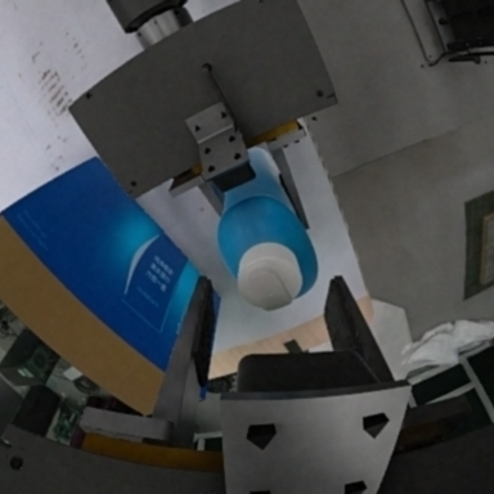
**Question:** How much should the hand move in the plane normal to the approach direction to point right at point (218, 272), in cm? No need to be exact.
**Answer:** Move 5 cm left and 12 cm down.

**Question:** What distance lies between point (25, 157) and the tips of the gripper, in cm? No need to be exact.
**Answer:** My estimate: 38 cm.

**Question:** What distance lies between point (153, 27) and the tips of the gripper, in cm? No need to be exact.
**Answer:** My estimate: 17 cm.

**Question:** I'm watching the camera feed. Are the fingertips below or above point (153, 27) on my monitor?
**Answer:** The fingertips appear below point (153, 27) in the shot.

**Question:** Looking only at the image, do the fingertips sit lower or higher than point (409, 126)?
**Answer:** In the image, the fingertips appear lower than point (409, 126).

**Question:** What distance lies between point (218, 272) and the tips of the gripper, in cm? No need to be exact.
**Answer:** My estimate: 25 cm.

